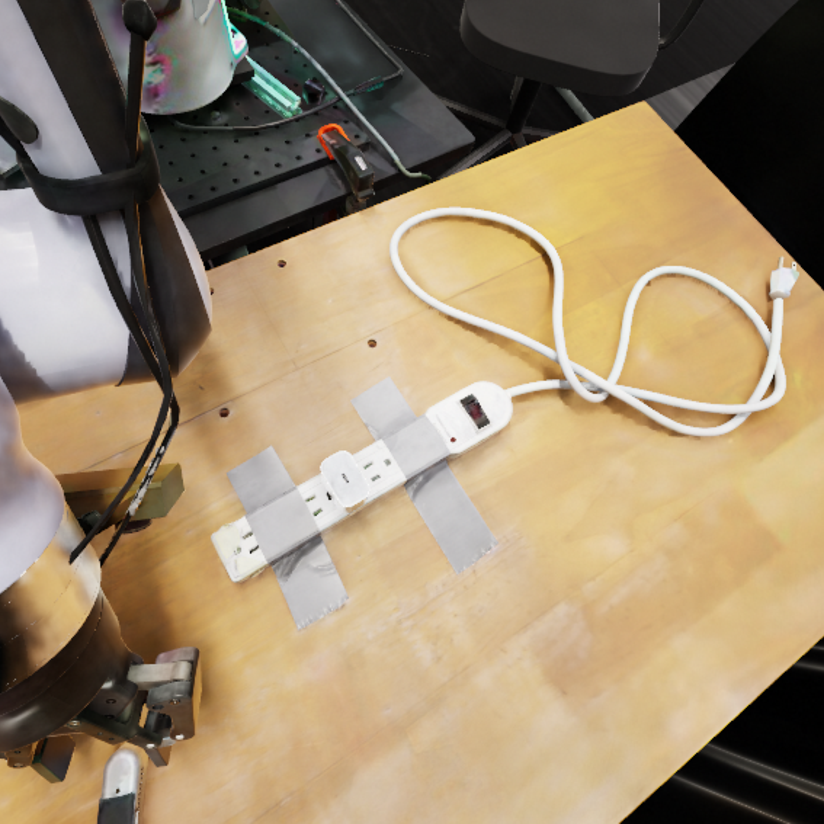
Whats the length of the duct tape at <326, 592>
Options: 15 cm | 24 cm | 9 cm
15 cm
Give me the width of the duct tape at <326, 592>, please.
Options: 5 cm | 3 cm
5 cm
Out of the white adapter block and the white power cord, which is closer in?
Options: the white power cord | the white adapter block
the white adapter block
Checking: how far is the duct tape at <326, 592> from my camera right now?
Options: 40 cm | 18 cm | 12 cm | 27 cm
40 cm
